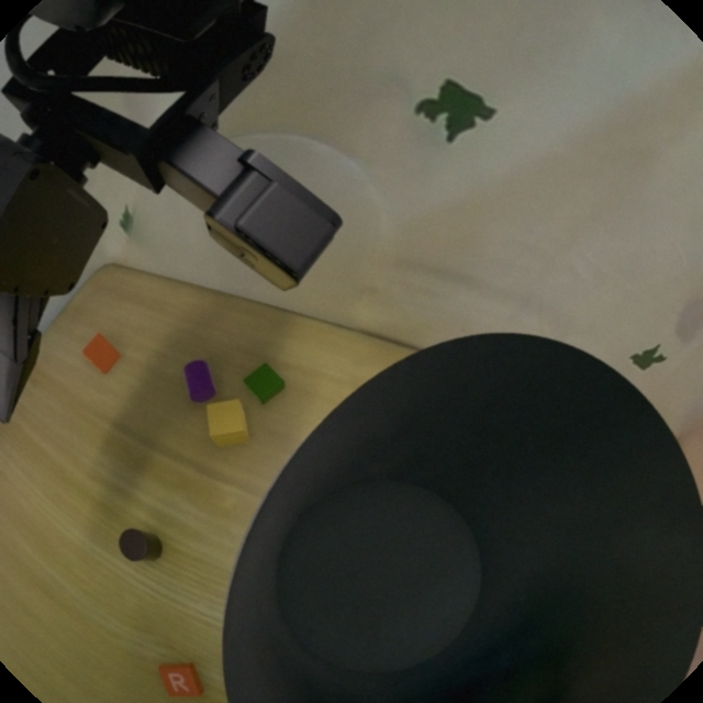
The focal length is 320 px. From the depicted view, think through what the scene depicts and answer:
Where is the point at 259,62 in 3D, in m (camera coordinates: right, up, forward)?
(-0.043, 0.135, 0.103)

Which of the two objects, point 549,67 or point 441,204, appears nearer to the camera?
point 549,67

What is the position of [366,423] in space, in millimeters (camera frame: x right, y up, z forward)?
(6, -28, 125)

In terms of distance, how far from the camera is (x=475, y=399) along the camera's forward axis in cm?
14.4

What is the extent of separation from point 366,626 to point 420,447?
0.544ft

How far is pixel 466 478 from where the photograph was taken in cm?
22.4

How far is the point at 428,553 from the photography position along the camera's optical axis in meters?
0.240

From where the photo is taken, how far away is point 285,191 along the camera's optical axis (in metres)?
0.095

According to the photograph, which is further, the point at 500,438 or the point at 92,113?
the point at 500,438

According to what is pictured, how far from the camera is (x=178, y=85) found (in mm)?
83

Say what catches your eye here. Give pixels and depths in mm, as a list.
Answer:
- dark round block (133, 549): 177 mm
- yellow cube block (224, 420): 259 mm
- green cube block (256, 380): 303 mm
- purple round block (202, 383): 278 mm
- red orange letter block (187, 677): 136 mm

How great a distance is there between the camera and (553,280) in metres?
0.250

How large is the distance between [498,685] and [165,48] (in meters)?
0.373

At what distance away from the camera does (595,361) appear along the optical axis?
10.6 centimetres

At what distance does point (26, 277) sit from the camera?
2.93 inches

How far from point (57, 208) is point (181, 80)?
68 millimetres

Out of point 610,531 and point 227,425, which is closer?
point 610,531

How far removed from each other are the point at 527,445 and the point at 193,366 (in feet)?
0.938
